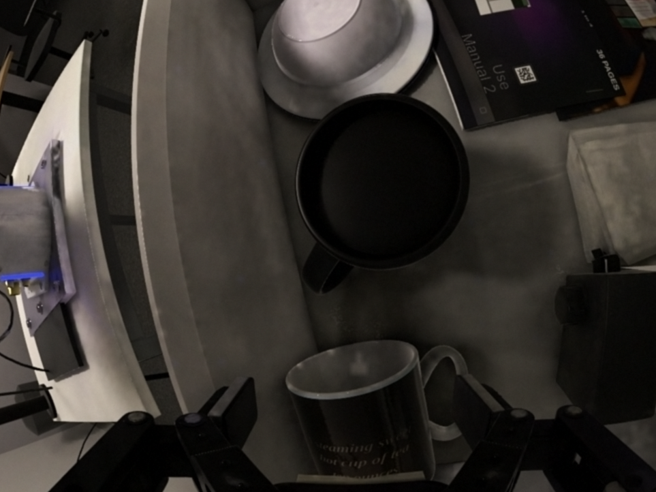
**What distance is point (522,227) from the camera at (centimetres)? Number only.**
19.6

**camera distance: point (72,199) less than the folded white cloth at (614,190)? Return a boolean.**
false

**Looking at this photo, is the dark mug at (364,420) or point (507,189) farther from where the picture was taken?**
point (507,189)

